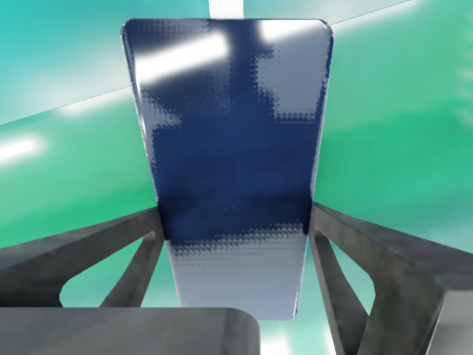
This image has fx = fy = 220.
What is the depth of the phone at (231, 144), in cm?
9.0
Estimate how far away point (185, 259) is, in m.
0.118
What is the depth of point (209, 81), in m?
0.080
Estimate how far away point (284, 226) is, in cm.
10.8
